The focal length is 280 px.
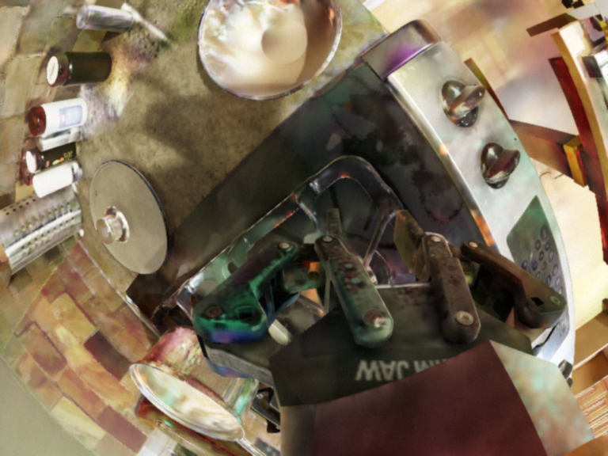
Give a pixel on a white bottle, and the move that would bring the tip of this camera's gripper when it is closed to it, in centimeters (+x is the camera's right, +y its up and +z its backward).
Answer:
(69, 115), offset (-38.4, 16.4, -11.5)

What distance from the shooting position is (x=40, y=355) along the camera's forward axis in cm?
28.9

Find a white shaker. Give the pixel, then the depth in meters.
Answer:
(48, 181), 0.302 meters

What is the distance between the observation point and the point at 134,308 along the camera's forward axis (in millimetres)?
487

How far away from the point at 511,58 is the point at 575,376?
1.218 m

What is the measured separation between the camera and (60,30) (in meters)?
0.184

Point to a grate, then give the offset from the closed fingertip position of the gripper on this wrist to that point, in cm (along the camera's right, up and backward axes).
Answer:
[302,199], offset (-3.9, 2.2, -7.0)

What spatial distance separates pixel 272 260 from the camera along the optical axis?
0.106m

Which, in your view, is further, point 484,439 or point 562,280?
point 562,280

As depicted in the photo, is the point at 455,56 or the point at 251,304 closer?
the point at 251,304

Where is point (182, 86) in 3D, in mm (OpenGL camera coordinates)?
(-140, 163, -271)

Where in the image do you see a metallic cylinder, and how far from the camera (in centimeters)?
(90, 13), 17.8 centimeters

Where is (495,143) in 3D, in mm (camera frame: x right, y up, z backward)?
(201, 89, -235)

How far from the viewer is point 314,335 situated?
7.6 centimetres

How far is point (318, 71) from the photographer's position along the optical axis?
185 mm

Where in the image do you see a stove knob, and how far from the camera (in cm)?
(459, 96), 21.4 cm

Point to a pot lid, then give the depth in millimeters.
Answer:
(133, 227), 348 millimeters

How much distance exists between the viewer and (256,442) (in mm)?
513

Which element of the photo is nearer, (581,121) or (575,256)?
(581,121)

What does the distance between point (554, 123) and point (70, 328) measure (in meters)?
1.751

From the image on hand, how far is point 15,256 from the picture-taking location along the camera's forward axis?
27.3cm

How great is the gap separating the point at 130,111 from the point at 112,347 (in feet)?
1.395

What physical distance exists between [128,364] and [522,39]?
1681mm
